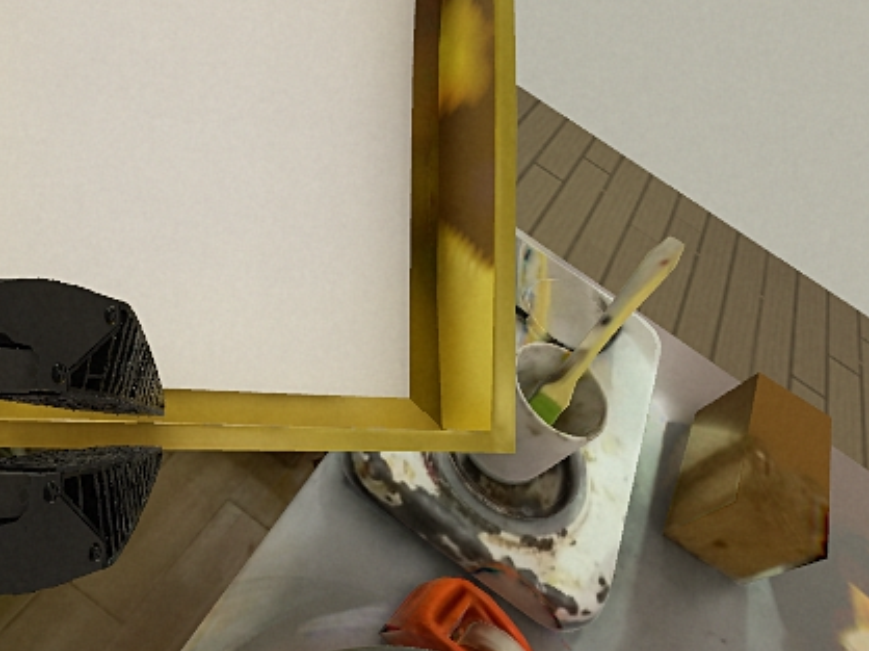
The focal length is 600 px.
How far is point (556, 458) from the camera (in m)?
0.434
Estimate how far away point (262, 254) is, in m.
0.264
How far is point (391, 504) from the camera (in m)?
0.442
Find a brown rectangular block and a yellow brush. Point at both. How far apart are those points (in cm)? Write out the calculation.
Brown rectangular block: pixel (724, 498), depth ≈ 48.3 cm
Yellow brush: pixel (549, 392), depth ≈ 44.7 cm
Gap across the image ≈ 17.4 cm
Depth gap = 48.3 - 44.7 = 3.6 cm
Distance = √(gap across the image² + depth gap²) = √(17.4² + 3.6²) = 17.8 cm
